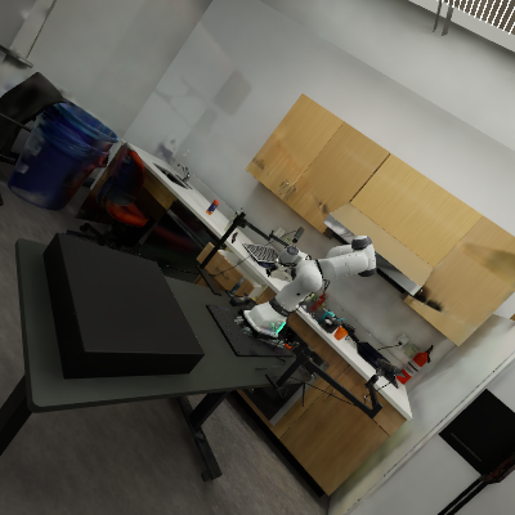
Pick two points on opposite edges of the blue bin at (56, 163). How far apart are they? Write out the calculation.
Real span: about 98.5 cm
Opposite edges: (32, 204), (88, 112)
Span in pixels = sqrt((88 - 32)^2 + (204 - 112)^2) = 108 px
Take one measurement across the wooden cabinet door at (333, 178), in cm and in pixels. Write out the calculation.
Real span: about 77.2 cm
Opposite edges: (303, 217), (368, 136)
Span in pixels = sqrt((368 - 303)^2 + (217 - 136)^2) = 104 px
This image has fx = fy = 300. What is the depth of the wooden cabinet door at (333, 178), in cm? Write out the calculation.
Depth = focal length * real span / span in pixels = 300 * 77.2 / 104 = 222.7 cm
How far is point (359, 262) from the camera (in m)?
1.46
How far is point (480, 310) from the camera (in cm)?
197.3
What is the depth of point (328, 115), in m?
2.38
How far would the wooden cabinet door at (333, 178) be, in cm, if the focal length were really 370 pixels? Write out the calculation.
Depth = focal length * real span / span in pixels = 370 * 77.2 / 104 = 274.7 cm
